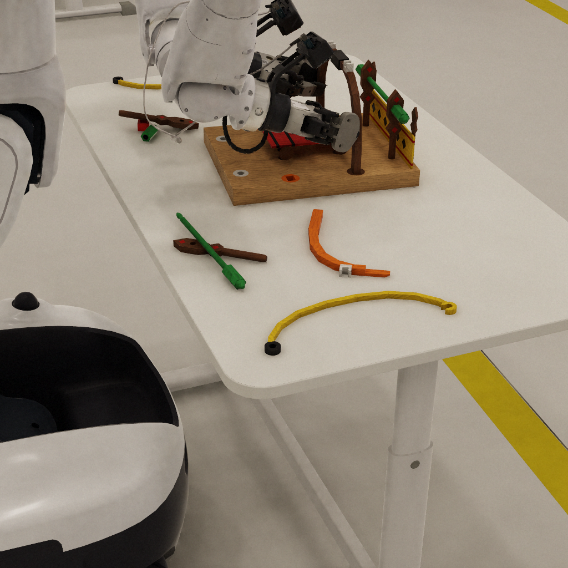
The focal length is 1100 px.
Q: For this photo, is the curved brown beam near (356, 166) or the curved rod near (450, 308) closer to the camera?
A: curved rod
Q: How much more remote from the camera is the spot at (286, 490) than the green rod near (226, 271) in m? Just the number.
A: 0.64
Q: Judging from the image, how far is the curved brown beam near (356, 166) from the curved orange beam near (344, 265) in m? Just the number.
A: 0.25
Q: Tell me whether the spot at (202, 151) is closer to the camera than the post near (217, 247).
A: no
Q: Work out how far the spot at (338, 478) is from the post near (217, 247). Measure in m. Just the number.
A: 0.77
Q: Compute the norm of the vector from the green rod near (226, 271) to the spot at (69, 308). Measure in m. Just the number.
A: 0.64
